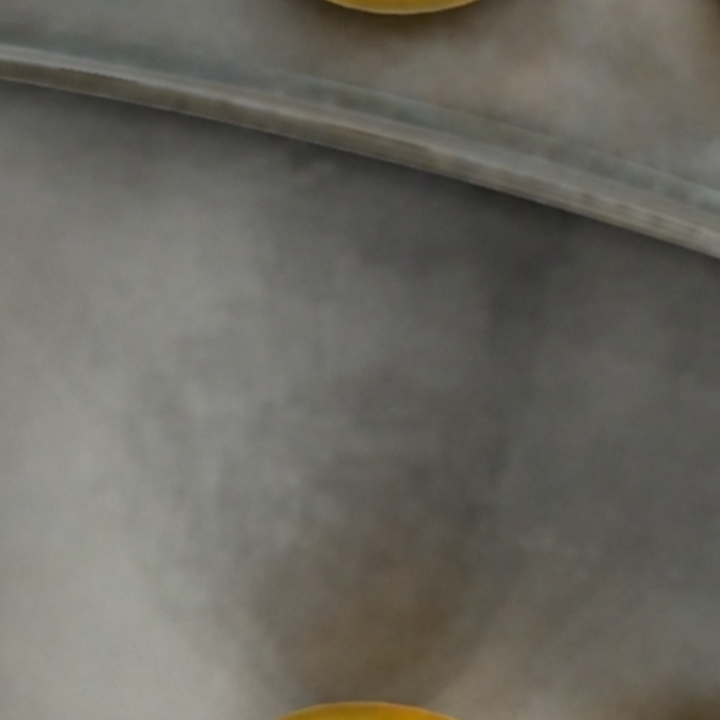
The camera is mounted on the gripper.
the spot at (x=40, y=422) camera distance (inches): 6
depth reading for the spot at (x=520, y=335) (inches): 6
spatial distance the spot at (x=520, y=335) to the spot at (x=420, y=388) (inches): 1
the spot at (x=469, y=246) z distance from camera (inches): 6
direct distance the spot at (x=129, y=373)–the spot at (x=469, y=246) (inches): 3
distance camera to the spot at (x=496, y=379) (inches): 6
the spot at (x=420, y=388) depth value (inches): 6
